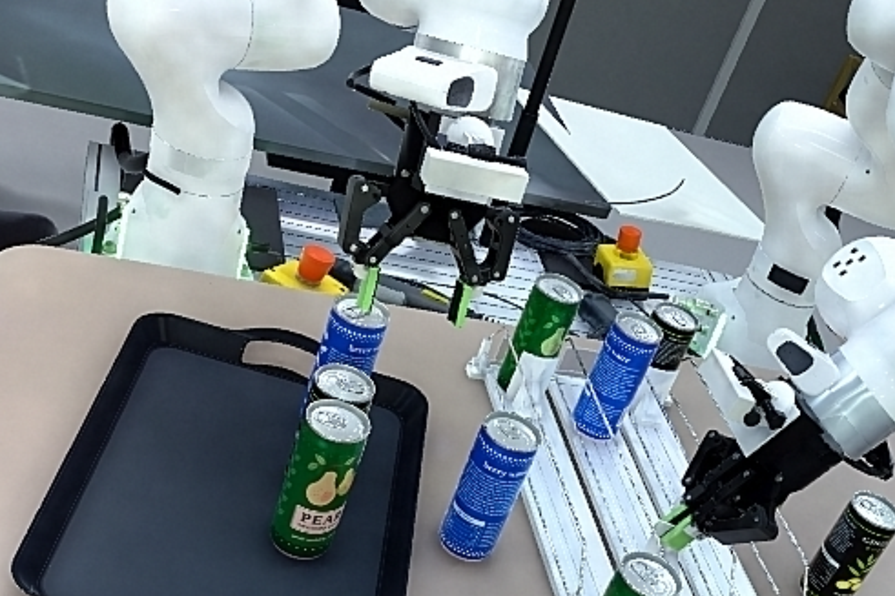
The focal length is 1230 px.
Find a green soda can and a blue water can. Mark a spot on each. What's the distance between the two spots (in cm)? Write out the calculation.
Green soda can: at (308, 525), depth ~ 99.0 cm
Blue water can: at (489, 463), depth ~ 102.7 cm
Offset across the image ~ 15.1 cm
Depth offset = 102.7 - 99.0 = 3.7 cm
Distance = sqrt(offset across the image**2 + depth offset**2) = sqrt(15.1**2 + 3.7**2) = 15.5 cm
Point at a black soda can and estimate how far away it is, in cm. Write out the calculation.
Location: (830, 593)
Edge pixels: (825, 536), (873, 567)
Size in the image = sqrt((873 - 825)**2 + (567 - 536)**2) = 57 px
Actual size ~ 5.2 cm
Depth = focal length * actual size / size in the image = 1230 * 5.2 / 57 = 112.2 cm
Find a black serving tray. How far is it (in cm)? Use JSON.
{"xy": [159, 456], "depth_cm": 105.6}
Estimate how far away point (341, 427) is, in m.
0.959
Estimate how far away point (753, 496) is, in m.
1.072
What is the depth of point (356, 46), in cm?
210.8
